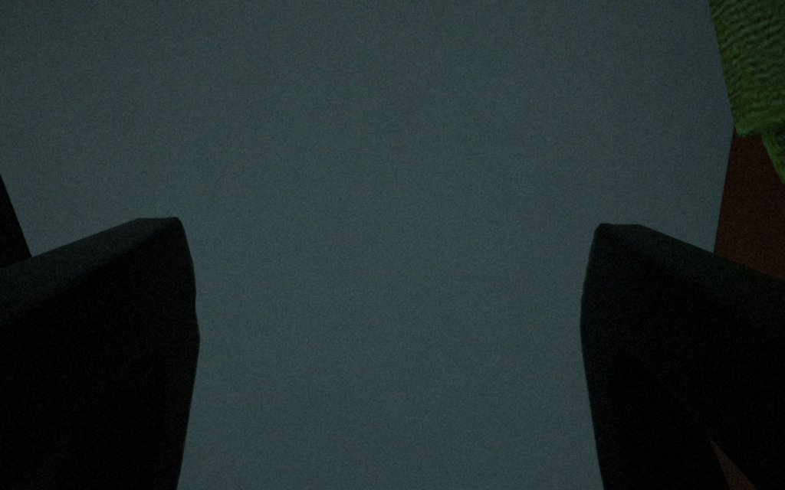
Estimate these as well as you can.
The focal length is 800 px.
Q1. In which lateral direction, left or right, does point [417, 76] sit relative to the gripper?
A1. right

Q2. Measured only along the gripper's pointing direction, how far away from the fingertips is point [637, 48]?
A2. roughly 28.6 cm

Q3. Is point [637, 48] rightward of where the gripper currently is?
A3. yes

